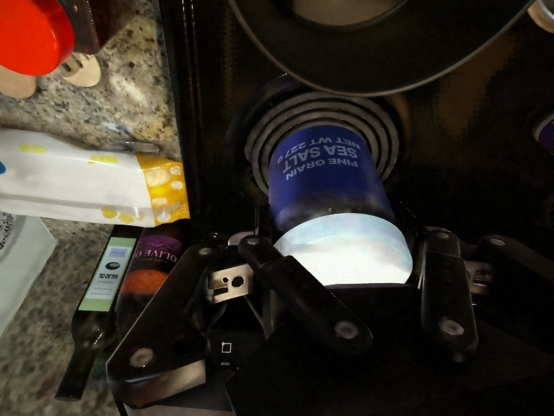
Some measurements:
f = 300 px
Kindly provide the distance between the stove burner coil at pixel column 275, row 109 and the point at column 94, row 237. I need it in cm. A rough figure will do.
46 cm
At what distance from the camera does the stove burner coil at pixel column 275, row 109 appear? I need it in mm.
321 mm
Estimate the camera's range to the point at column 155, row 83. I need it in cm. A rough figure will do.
36 cm
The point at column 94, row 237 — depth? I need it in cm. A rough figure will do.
58 cm
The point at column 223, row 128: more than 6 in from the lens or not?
Yes
